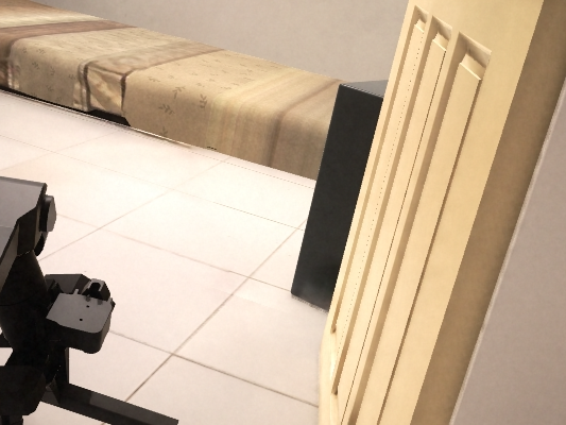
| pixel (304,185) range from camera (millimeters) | 2523 |
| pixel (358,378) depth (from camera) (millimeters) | 950 |
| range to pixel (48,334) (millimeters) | 751 |
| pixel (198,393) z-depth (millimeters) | 1285 |
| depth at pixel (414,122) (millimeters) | 966 |
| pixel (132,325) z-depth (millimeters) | 1449 |
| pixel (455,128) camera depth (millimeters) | 723 |
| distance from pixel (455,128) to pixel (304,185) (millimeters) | 1802 |
